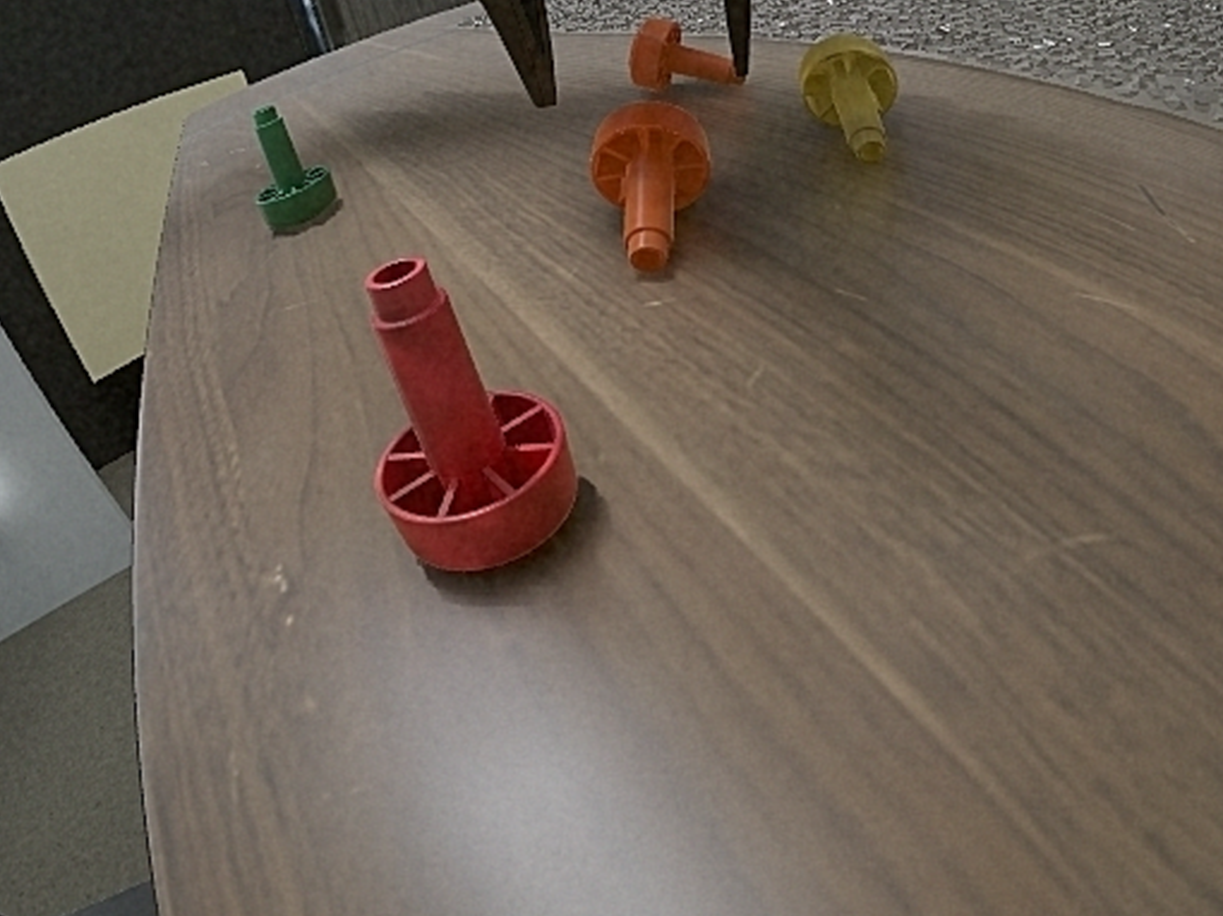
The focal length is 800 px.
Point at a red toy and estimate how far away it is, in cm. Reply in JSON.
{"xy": [488, 478], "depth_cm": 12.7}
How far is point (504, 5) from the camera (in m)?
0.185
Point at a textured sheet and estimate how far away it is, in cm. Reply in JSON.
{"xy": [1101, 29], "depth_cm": 32.5}
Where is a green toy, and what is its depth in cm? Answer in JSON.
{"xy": [300, 185], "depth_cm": 29.5}
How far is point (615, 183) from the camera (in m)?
0.227
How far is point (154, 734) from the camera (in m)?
0.117
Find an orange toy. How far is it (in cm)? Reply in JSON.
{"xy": [670, 149], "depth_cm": 20.6}
